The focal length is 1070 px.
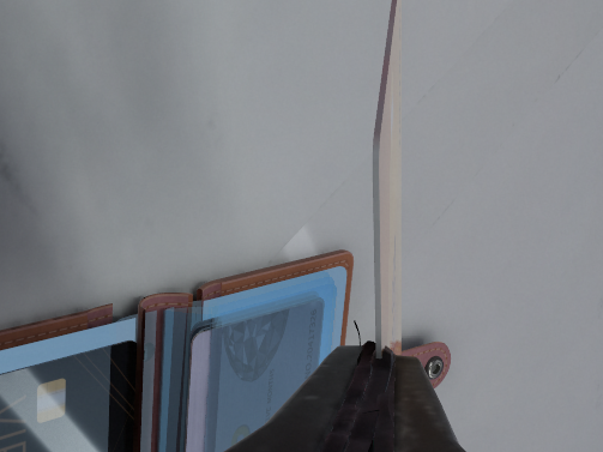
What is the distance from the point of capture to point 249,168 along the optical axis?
0.32 m

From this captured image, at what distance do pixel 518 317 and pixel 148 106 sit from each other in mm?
231

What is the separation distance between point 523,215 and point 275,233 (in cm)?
14.5

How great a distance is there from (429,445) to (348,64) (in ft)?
0.81

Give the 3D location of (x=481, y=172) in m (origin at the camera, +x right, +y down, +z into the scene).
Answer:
(0.070, -0.021, 0.412)

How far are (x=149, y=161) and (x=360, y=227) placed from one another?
0.319ft

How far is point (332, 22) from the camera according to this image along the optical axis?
13.07 inches

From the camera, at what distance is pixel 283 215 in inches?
13.34

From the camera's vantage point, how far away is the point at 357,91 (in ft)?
1.14

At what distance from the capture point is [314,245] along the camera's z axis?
1.159 feet

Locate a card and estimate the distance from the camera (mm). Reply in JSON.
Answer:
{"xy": [386, 118], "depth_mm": 133}

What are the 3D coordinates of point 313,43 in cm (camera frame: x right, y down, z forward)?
(0.4, -5.6, 32.8)

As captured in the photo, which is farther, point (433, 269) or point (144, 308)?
point (433, 269)

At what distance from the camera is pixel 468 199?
41.0 centimetres

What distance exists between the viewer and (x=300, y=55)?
0.33 m

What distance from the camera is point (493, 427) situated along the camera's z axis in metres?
0.47
